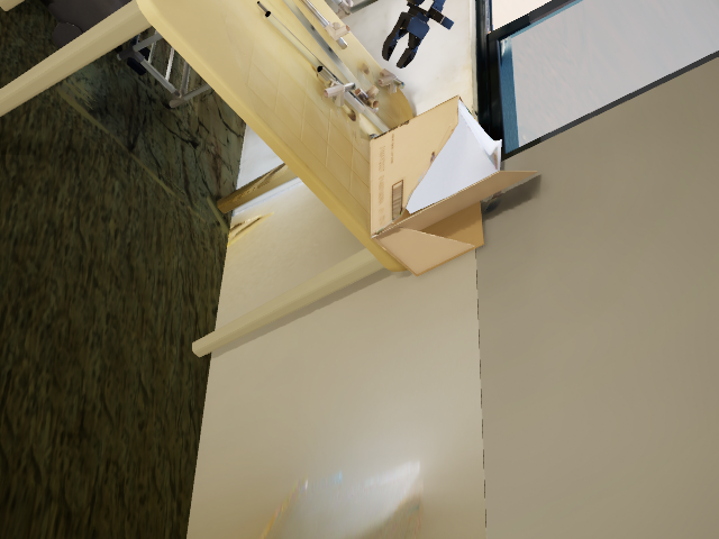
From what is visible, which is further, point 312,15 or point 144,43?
point 144,43

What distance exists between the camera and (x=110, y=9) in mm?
3696

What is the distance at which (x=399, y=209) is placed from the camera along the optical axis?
328.7 cm

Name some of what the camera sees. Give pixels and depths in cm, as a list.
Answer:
- pole rack [138, 57]: 401.2 cm
- thick long silver pole [307, 52]: 339.2 cm
- brown cardboard box [409, 164]: 336.5 cm
- pipe connector [338, 92]: 340.7 cm

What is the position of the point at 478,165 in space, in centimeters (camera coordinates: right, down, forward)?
(32.8, -28.8, 345.5)

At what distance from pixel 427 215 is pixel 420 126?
0.285 m

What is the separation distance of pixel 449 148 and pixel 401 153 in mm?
138

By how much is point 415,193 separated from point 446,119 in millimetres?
254

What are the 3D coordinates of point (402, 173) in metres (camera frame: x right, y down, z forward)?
(0.117, -0.259, 3.360)

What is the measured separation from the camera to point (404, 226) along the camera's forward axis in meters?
3.335

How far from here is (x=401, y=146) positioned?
3.437 m

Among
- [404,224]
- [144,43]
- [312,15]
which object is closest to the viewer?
[404,224]

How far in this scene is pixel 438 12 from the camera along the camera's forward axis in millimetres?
3506

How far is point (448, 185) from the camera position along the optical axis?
3.502m

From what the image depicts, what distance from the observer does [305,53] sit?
3.392 metres

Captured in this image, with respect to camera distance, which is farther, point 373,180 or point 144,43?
point 144,43

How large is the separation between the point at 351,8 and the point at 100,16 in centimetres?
75.8

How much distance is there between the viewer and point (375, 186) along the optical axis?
341.1 cm
